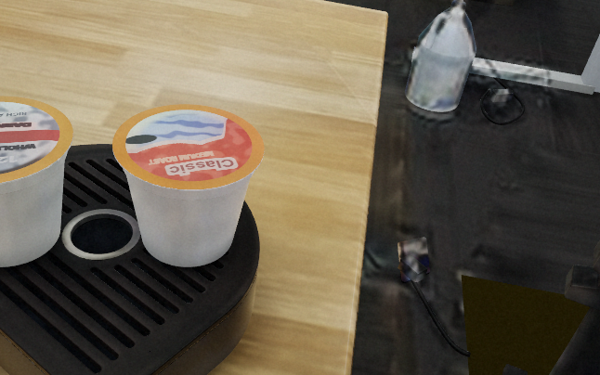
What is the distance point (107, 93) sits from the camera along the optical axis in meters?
0.38

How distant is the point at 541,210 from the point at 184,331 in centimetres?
151.6

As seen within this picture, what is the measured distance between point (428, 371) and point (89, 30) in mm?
924

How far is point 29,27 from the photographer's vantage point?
0.43m

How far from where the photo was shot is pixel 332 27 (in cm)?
49.0

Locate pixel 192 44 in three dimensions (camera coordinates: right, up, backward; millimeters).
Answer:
(-73, 97, -440)

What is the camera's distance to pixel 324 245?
0.30 metres

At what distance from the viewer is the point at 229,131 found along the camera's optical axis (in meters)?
0.23

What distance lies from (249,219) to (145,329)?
6.6 cm

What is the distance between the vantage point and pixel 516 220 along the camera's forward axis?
5.060 feet

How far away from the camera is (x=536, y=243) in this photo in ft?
4.86

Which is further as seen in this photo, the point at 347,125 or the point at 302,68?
the point at 302,68

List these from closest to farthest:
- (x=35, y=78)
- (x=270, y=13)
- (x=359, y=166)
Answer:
(x=359, y=166) → (x=35, y=78) → (x=270, y=13)

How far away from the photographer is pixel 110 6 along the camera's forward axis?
469 millimetres

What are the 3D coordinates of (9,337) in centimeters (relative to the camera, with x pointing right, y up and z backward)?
(-9.1, -4.7, -20.2)

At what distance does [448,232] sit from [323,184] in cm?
119.2

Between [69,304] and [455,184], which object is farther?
[455,184]
